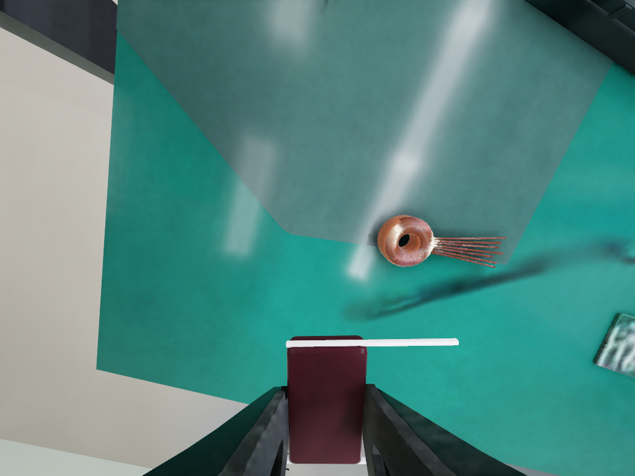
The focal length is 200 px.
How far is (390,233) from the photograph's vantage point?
4.79 inches

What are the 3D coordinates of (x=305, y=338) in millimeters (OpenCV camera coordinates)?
(-3, 27, 54)

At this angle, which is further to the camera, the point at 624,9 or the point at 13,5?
the point at 13,5

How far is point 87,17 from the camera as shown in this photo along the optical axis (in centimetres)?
16.3

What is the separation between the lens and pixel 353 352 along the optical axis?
0.168ft

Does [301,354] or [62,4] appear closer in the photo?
[301,354]

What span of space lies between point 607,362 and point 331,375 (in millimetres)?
267

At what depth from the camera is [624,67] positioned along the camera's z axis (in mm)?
116

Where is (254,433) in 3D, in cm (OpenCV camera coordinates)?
(-1.0, 3.0, 3.1)

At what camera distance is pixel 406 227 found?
12.0 centimetres

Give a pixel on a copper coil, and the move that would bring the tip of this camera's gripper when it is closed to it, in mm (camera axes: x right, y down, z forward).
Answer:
[402, 258], offset (51, -38, 65)

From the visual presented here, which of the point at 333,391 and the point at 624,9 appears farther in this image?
the point at 624,9

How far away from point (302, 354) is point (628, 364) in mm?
292

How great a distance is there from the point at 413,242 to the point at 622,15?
14.5cm

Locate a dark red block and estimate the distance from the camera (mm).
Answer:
[338,414], 56 mm

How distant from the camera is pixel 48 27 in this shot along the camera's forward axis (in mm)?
144

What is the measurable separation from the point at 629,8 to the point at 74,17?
0.346 m

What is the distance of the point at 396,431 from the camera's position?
3.3cm

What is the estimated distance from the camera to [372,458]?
1.83 inches
